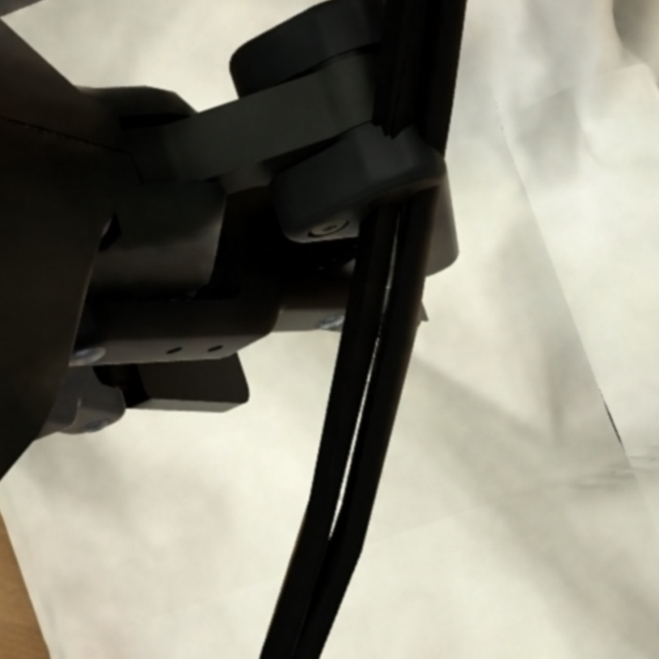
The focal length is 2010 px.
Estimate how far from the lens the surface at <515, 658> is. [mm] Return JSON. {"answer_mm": 499}
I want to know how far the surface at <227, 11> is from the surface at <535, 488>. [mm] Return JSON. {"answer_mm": 139}
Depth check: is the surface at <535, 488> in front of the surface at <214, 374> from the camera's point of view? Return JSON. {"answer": false}
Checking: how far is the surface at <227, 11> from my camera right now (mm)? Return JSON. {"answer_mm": 494}
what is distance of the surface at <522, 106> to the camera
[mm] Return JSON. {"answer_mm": 475}
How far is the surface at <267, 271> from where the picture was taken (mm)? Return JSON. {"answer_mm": 304}
